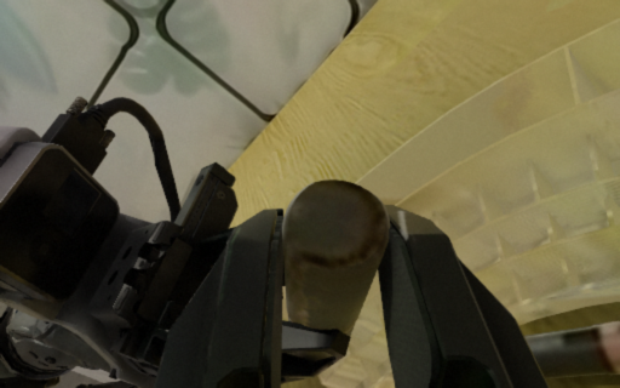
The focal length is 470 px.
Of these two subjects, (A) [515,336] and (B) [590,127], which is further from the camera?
(B) [590,127]

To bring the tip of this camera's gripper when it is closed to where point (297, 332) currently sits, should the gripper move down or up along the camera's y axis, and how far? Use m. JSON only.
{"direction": "down", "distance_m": 0.028}

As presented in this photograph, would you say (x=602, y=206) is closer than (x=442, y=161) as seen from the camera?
Yes

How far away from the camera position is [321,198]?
0.091 meters

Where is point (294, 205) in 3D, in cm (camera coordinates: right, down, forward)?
(-0.3, 0.2, 9.0)

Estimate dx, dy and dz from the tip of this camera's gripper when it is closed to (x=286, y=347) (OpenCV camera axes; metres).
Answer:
(-0.011, 0.032, 0.004)

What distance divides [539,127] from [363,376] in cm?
15.9

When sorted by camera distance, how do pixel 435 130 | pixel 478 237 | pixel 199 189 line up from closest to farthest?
1. pixel 199 189
2. pixel 478 237
3. pixel 435 130

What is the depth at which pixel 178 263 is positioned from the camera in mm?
170

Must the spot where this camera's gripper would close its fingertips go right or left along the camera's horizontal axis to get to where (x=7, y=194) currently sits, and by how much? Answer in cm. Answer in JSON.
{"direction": "left", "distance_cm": 9.3}

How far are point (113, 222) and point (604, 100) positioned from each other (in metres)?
0.208

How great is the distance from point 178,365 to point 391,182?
0.257 metres

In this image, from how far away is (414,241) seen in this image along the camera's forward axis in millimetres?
78

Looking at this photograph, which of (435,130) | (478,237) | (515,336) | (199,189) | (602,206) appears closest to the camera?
(515,336)

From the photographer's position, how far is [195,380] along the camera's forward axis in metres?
0.064

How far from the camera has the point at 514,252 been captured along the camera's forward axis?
0.238 m

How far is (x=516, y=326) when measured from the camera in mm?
71

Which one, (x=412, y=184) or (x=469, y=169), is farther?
(x=412, y=184)

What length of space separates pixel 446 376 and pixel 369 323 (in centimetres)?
21.9

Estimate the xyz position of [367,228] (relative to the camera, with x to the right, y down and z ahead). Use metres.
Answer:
(0.011, 0.006, 0.088)

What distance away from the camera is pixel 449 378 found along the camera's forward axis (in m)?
0.061

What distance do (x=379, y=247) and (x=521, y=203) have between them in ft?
0.646

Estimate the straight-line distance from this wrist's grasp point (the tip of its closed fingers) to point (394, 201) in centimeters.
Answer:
21.6

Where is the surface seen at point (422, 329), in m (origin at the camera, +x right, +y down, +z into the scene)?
(0.015, 0.019, 0.066)

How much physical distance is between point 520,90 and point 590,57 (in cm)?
3.6

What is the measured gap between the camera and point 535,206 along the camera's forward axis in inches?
8.63

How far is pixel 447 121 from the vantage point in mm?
282
